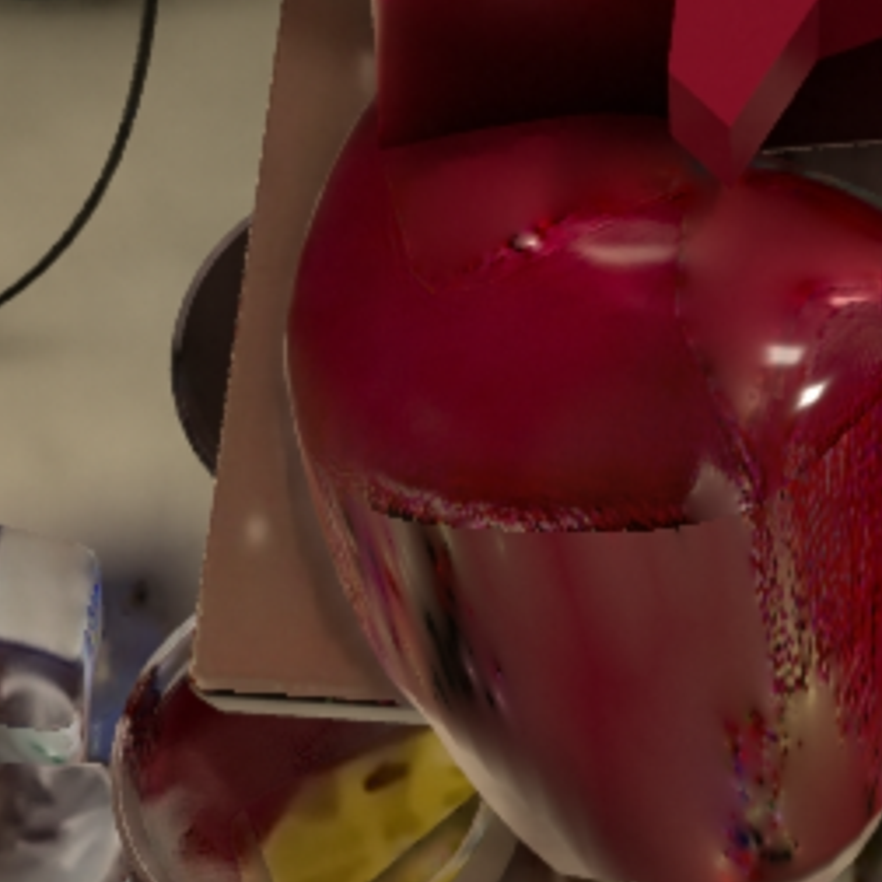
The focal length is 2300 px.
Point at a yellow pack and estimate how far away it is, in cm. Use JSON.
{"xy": [369, 803], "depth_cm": 94.0}
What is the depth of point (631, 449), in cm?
37.5
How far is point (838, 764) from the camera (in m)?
0.393
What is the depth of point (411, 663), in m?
0.404
